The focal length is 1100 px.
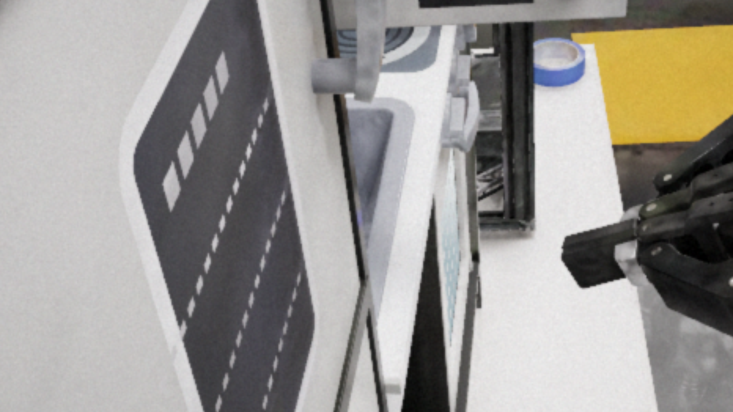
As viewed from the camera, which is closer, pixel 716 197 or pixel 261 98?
pixel 261 98

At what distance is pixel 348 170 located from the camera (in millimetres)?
492

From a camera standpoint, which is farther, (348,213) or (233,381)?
(348,213)

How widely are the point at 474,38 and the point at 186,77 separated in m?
0.74

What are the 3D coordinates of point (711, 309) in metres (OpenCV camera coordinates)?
(0.131, 0.039, 0.414)

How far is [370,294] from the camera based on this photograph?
0.54 metres

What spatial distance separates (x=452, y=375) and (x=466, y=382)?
0.210 feet

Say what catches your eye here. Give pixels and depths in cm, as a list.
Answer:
- blue tape roll (570, 74): 172.7 cm

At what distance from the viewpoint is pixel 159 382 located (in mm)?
265

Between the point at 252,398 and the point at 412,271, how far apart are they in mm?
325

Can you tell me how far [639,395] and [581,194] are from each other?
0.37m

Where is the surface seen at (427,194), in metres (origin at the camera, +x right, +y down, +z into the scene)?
(0.040, -0.008, 0.719)

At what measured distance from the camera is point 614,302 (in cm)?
135.4

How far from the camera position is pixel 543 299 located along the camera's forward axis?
53.98 inches

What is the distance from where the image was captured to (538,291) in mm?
1383

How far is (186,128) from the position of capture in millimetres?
282

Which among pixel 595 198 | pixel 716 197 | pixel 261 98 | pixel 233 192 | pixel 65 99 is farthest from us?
pixel 595 198

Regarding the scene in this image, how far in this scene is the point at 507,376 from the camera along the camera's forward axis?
50.32 inches
